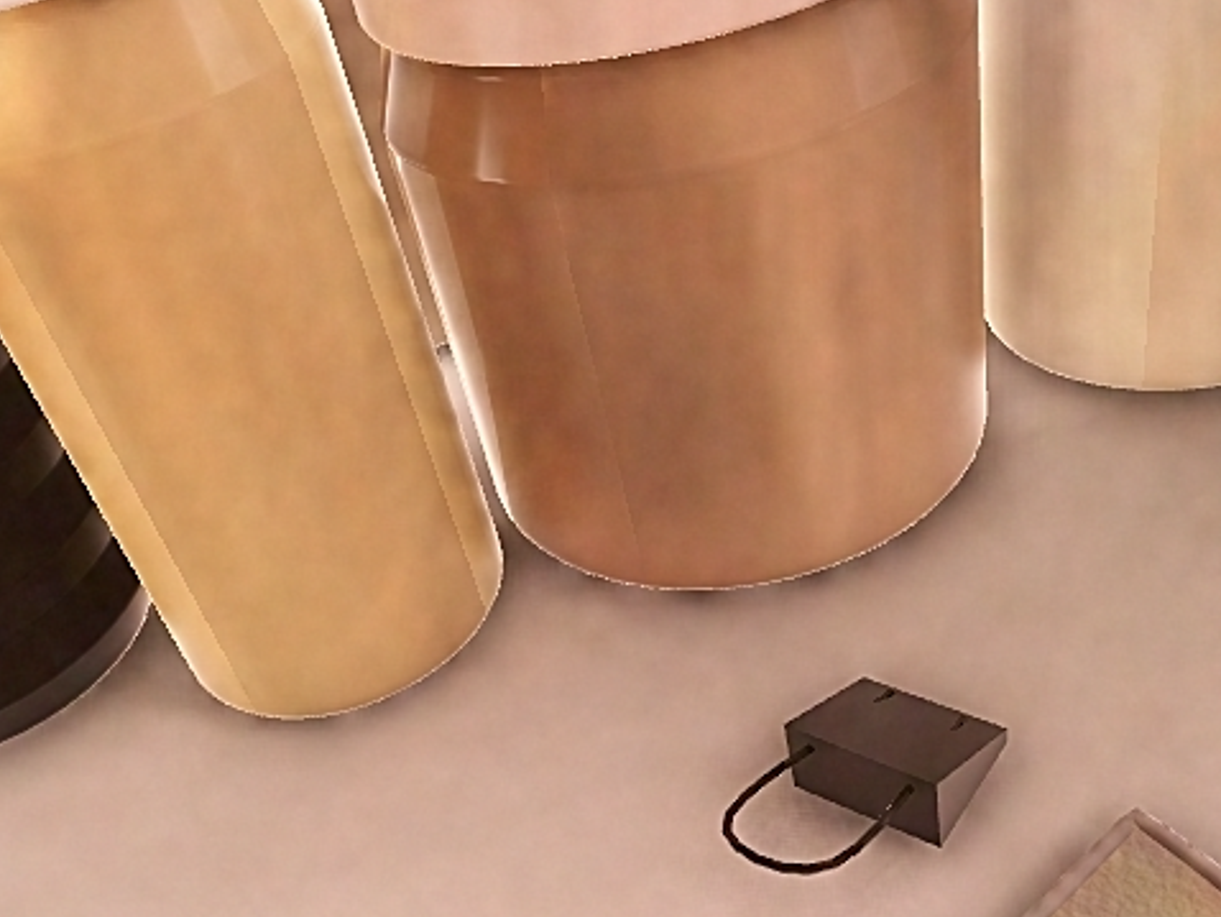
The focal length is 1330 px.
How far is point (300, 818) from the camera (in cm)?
21.7
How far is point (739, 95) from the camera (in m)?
0.18
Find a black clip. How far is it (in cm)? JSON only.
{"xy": [890, 736], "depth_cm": 19.1}
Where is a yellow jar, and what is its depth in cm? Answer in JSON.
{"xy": [320, 563], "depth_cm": 21.1}
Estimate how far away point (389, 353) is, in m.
0.20
